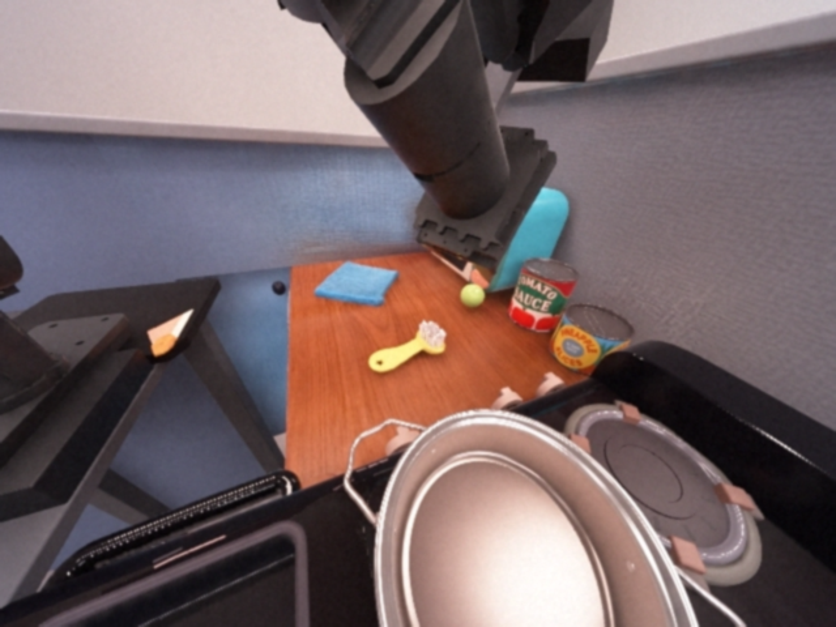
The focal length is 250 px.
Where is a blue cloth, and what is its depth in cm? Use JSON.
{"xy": [362, 281], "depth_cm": 40.6}
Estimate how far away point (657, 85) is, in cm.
24.7
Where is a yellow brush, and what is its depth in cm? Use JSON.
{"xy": [430, 344], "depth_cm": 28.1}
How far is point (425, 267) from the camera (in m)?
0.486
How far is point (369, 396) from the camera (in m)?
0.239
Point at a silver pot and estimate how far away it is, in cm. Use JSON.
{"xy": [455, 523], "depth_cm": 11.2}
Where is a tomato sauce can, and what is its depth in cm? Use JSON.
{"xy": [530, 307], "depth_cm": 31.9}
